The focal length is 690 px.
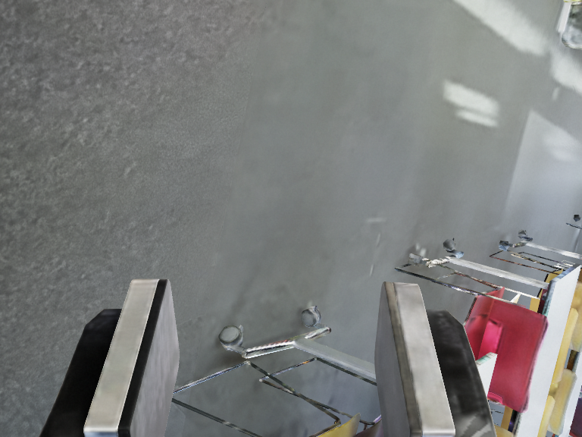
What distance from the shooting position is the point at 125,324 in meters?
0.112

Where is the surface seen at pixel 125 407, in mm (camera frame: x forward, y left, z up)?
(97, 23, -27)

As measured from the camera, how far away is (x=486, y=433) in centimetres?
9.8

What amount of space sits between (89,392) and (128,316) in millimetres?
14

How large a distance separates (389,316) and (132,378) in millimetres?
42

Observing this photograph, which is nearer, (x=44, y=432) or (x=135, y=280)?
(x=44, y=432)

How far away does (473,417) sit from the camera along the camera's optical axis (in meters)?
0.101

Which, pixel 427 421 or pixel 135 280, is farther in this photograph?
pixel 135 280

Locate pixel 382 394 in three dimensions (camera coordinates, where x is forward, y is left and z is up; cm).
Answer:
(12.3, -1.6, -3.1)

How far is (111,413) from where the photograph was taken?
9.7 cm

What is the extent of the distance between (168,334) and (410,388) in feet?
0.150

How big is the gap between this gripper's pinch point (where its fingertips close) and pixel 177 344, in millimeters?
19

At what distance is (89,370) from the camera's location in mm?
109

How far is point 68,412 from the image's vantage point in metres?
0.102

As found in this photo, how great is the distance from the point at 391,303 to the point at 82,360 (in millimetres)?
51

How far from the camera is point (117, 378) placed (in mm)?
102

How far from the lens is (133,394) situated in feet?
0.327

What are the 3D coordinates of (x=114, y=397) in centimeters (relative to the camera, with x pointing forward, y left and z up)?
(9.9, 2.5, -2.6)

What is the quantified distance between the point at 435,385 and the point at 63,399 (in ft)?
0.182

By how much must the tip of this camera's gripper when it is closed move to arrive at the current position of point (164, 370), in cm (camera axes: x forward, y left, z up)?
(-1.3, 1.9, -0.8)

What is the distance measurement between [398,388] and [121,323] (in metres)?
0.045

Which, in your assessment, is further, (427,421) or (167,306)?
(167,306)

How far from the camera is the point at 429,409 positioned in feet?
0.318

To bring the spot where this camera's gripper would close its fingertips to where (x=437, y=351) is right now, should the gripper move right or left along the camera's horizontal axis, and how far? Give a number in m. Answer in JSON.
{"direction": "right", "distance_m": 0.027}
